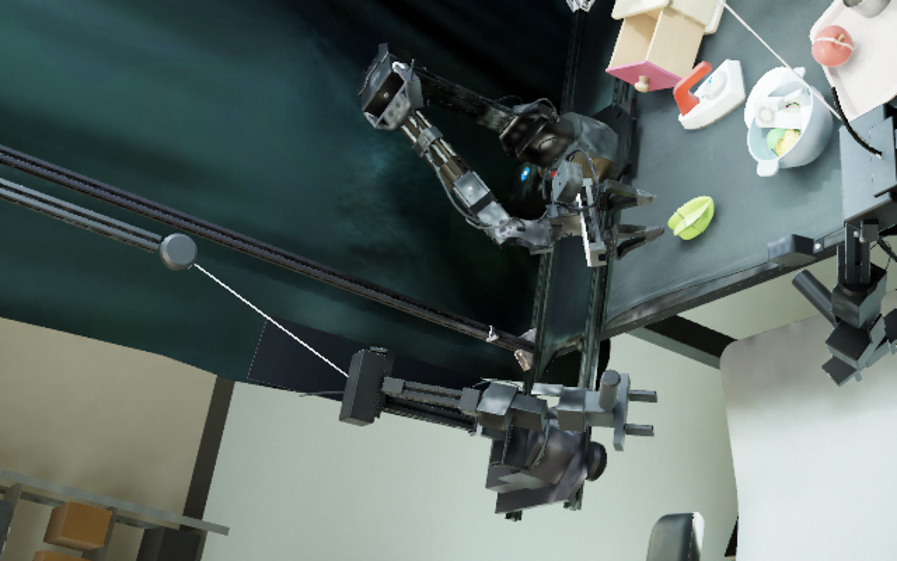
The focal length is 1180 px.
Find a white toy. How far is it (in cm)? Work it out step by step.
Position in the image: (705, 100)
Edge pixels: (675, 99), (745, 87)
Apparent size = sqrt((745 - 675)^2 + (99 - 87)^2) = 71 px
Real size: about 10.7 cm
Distance = focal length * real size / apparent size = 1180 * 10.7 / 71 = 177.8 cm
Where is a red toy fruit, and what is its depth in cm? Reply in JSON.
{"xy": [838, 32], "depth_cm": 155.7}
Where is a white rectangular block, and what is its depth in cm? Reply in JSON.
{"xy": [763, 105], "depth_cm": 160.5}
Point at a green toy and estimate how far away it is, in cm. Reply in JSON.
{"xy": [701, 211], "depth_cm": 171.5}
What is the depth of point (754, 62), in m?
1.771
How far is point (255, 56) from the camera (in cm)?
192.8
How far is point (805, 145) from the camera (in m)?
1.541
